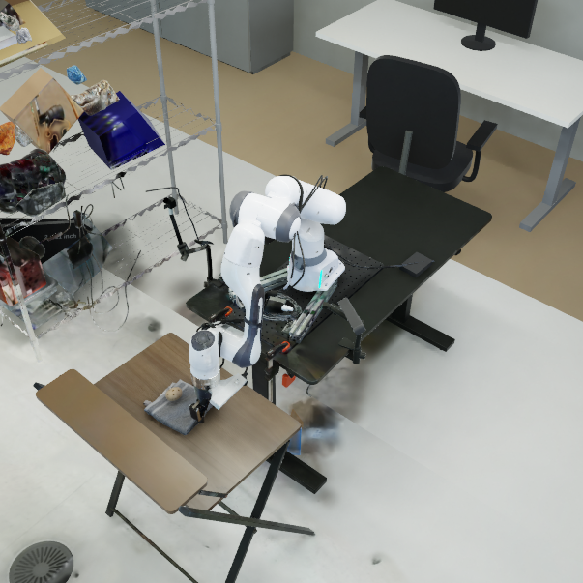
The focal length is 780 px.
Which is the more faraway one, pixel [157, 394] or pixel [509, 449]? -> pixel [509, 449]
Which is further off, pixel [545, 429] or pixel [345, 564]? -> pixel [545, 429]
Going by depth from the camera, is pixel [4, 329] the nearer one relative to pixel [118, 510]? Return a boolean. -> false
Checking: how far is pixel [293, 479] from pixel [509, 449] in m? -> 0.94 m
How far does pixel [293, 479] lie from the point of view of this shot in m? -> 3.10 m
